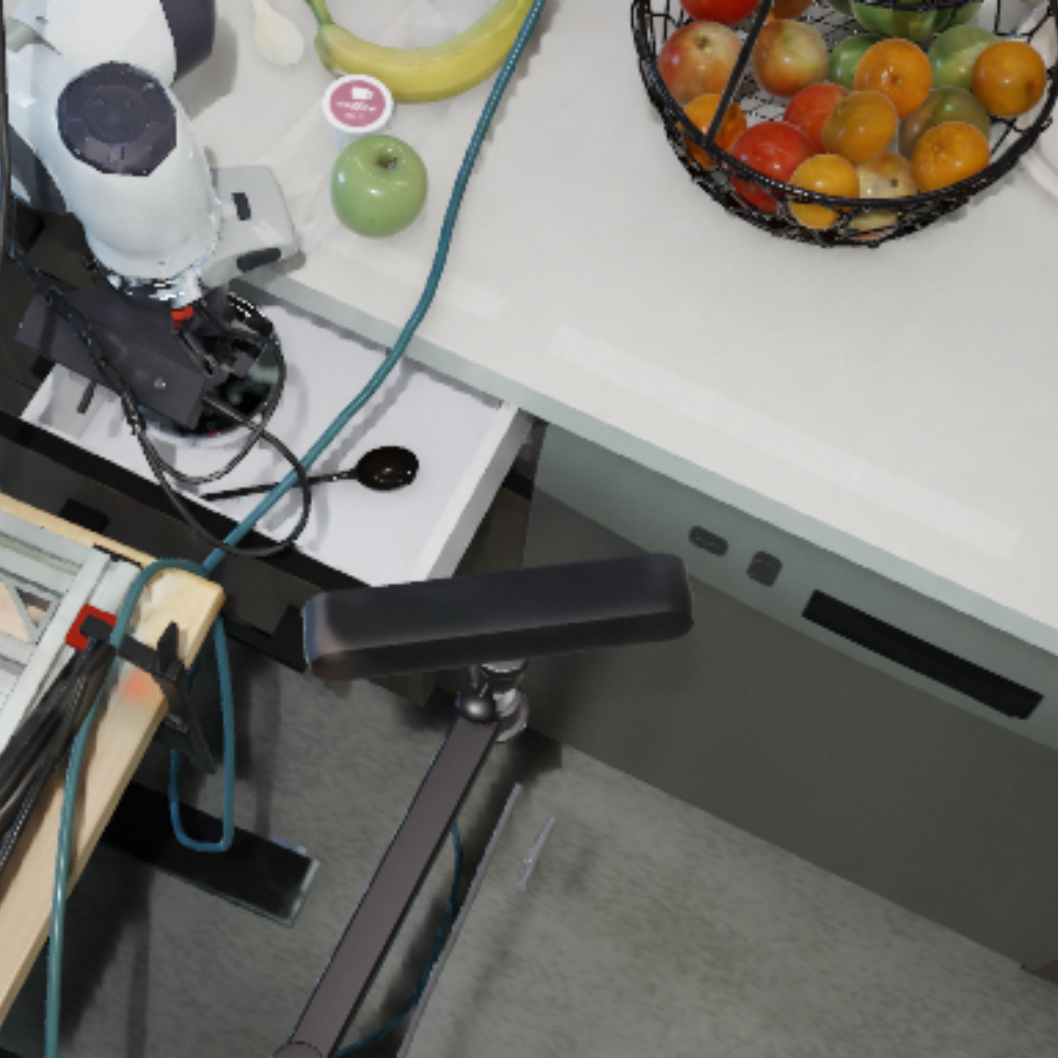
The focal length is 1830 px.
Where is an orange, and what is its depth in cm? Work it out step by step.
Pixel: (849, 130)
Edges: (836, 104), (882, 151)
Apparent size = √((882 − 836)² + (151 − 104)²) = 66 px
Actual size ≈ 4.8 cm
Depth = focal length × actual size ÷ apparent size = 1830 × 4.8 ÷ 66 = 133.1 cm
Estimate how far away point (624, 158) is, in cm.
137.2
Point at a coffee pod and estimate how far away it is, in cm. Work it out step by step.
Pixel: (345, 100)
Edges: (327, 118), (391, 95)
Apparent size = √((391 − 327)² + (118 − 95)²) = 68 px
Actual size ≈ 4.9 cm
Depth = focal length × actual size ÷ apparent size = 1830 × 4.9 ÷ 68 = 131.9 cm
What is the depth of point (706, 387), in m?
1.303
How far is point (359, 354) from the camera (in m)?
1.487
